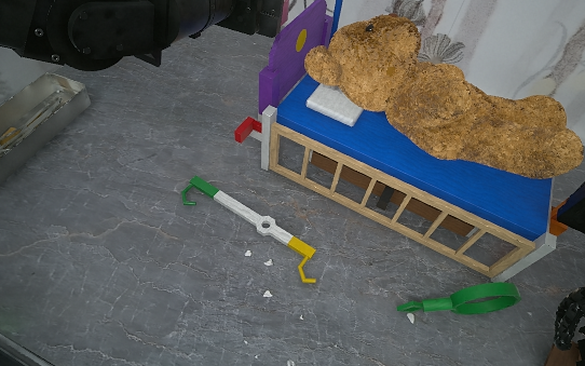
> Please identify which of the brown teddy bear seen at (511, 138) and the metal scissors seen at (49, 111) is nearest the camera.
the brown teddy bear
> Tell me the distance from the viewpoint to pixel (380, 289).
0.444 meters
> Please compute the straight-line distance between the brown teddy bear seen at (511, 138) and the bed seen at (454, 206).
0.096 meters
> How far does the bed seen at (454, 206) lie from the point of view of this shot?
0.413 meters
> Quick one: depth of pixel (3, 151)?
0.506 meters
